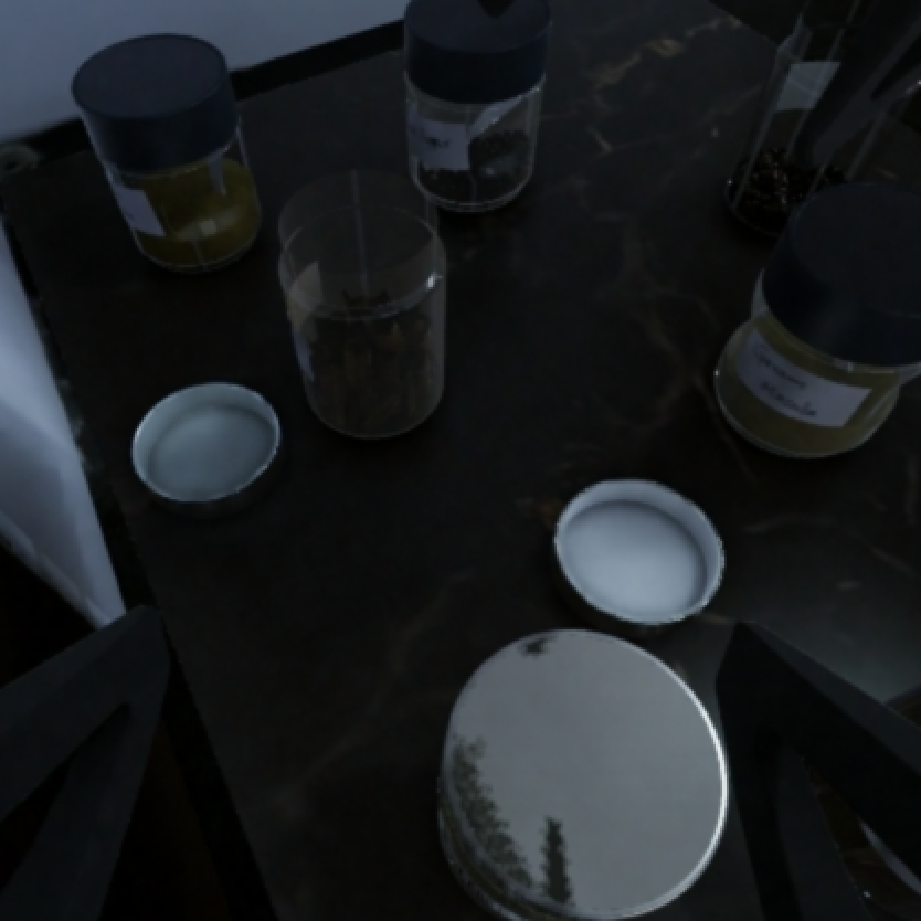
Q: lateral offset of the coriander powder jar near (204, 208) from the end effector's fingertips. No need to be exact.
Approximately 15cm left.

Please report the distance between the lens and the garam masala jar near (849, 403). No need to be exact.
Around 33cm.

Is the cinnamon jar near (369, 372) within a radius of 19cm around the gripper fingertips?
no

Tell me whether the black pepper jar near (500, 149) is left or right of the end effector.
Confirmed: right.

Tell me how far the end effector's fingertips are from the spot at (705, 319). No need to be exact.
39cm in a straight line.

Work out how far the gripper fingertips are from the spot at (186, 442). No need to be exact.
roughly 32cm

How far should you strafe to line up with the garam masala jar near (849, 403)? No need to be exact.
Approximately 19cm right.

lateral offset of the spot at (272, 290) from the gripper fingers? No need to be exact.
11cm left, roughly.

